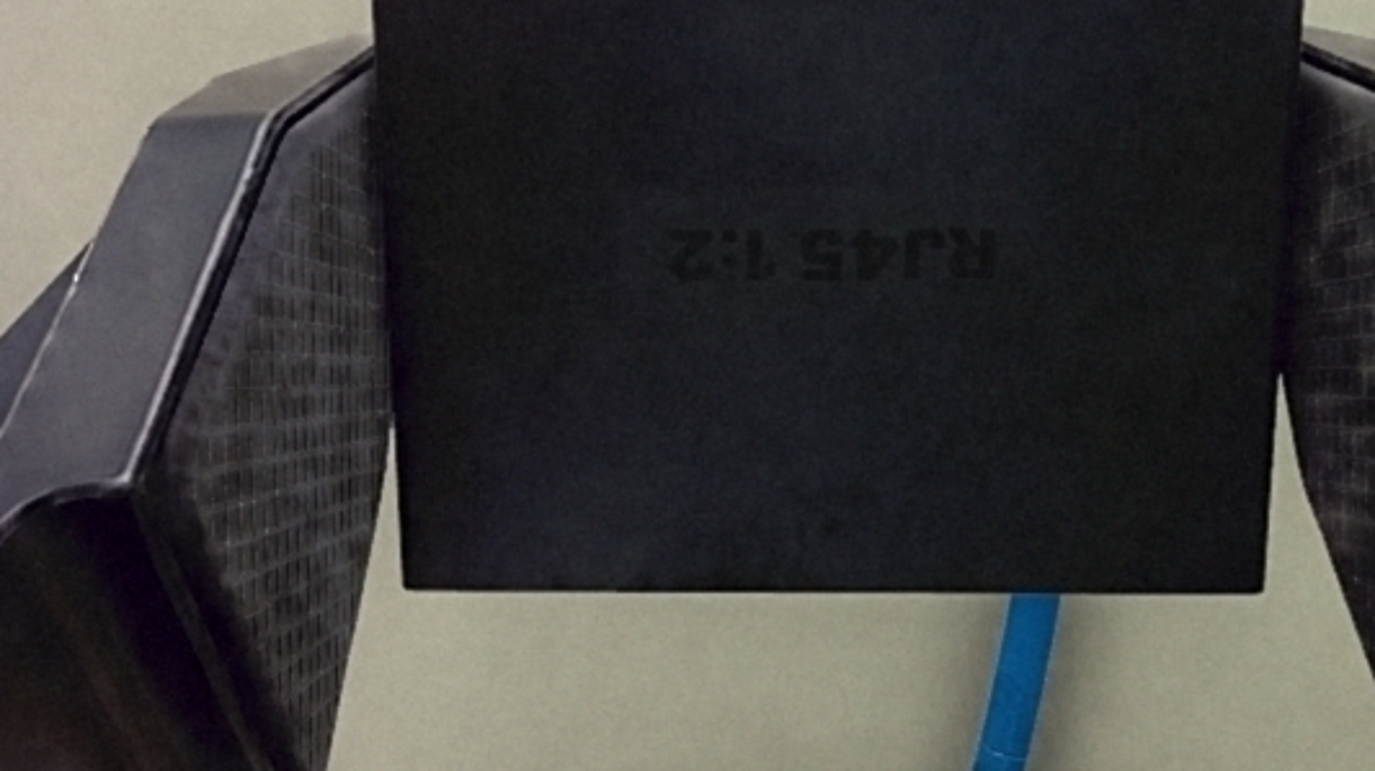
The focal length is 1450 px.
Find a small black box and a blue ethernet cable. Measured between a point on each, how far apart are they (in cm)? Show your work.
Small black box: at (976, 264), depth ≈ 8.9 cm
Blue ethernet cable: at (1007, 718), depth ≈ 15.0 cm
Difference in the image plane ≈ 4.7 cm
Depth difference = 15.0 - 8.9 = 6.1 cm
Distance = sqrt(difference in the image plane^2 + depth difference^2) = sqrt(4.7^2 + 6.1^2) = 7.7 cm
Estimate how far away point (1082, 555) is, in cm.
9.2
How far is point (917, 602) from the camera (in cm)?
16.3
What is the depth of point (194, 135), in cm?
7.3
